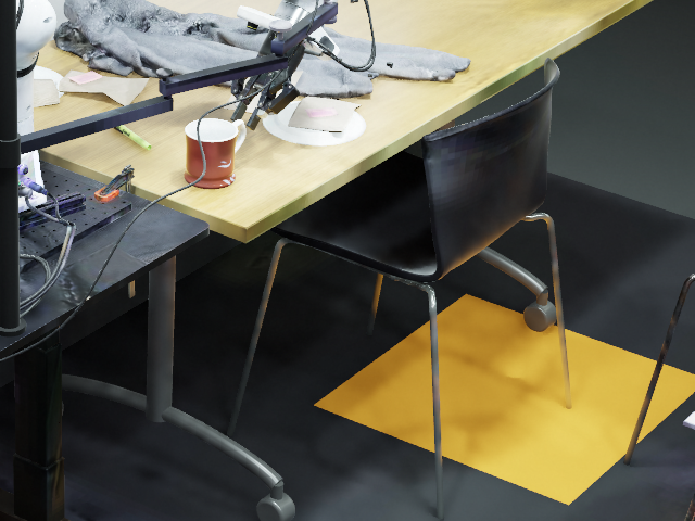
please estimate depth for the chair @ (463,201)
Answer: About 478 centimeters.
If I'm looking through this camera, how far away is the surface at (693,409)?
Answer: About 537 centimeters.
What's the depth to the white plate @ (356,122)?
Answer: About 469 centimeters.
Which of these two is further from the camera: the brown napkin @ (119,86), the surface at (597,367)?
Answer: The surface at (597,367).
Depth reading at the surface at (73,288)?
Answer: About 409 centimeters.
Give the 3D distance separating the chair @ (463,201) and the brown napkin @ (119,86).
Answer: About 68 centimeters.
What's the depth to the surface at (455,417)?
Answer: About 529 centimeters.
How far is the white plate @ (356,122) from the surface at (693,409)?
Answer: About 113 centimeters.
